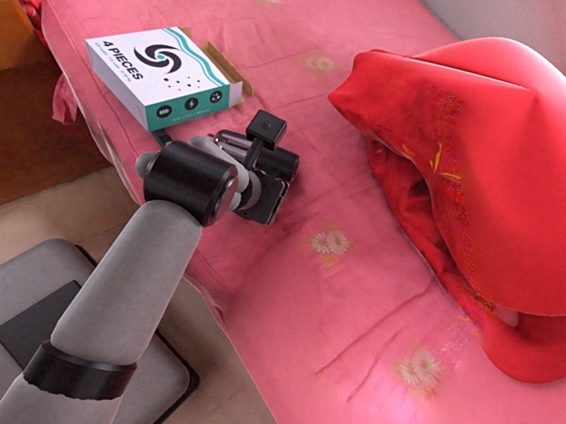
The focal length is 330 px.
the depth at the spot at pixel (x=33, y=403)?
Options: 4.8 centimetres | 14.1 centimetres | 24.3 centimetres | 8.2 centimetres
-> 24.3 centimetres
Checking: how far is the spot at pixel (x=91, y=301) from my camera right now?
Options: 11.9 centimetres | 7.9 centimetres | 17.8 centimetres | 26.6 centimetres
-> 26.6 centimetres
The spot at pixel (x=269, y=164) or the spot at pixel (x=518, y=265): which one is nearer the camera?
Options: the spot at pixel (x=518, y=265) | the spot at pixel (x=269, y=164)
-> the spot at pixel (x=518, y=265)
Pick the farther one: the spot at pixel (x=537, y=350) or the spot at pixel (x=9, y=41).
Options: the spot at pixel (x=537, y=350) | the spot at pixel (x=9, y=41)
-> the spot at pixel (x=9, y=41)
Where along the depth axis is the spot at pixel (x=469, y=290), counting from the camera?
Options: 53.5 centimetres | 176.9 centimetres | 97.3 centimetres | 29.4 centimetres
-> 53.5 centimetres
